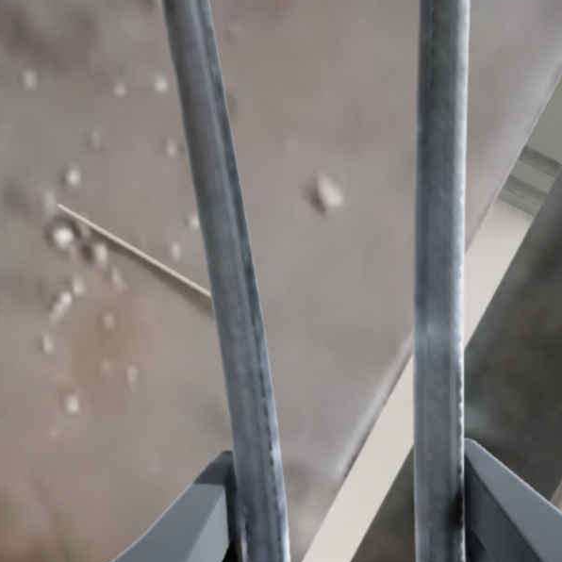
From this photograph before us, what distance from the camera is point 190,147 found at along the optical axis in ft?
0.296

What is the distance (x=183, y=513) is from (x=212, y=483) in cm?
1.0

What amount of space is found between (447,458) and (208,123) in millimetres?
56

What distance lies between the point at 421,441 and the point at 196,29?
0.205 feet

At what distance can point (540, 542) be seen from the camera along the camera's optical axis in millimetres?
72

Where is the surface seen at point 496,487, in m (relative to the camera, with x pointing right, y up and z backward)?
(0.029, -0.028, -0.087)

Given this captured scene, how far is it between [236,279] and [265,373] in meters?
0.014

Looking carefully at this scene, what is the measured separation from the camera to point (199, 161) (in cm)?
9.0

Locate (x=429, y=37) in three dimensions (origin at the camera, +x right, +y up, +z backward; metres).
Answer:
(0.018, 0.030, -0.086)

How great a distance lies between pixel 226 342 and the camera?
3.62 inches

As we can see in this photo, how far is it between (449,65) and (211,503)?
0.064 m

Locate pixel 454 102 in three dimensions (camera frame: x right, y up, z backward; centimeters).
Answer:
(2.2, 2.2, -8.6)

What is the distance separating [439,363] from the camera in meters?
0.091

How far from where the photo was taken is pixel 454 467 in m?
0.094

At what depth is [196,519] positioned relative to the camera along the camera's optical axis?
0.279 feet

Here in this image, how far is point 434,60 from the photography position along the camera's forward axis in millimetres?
86

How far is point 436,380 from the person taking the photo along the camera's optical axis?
0.301 ft
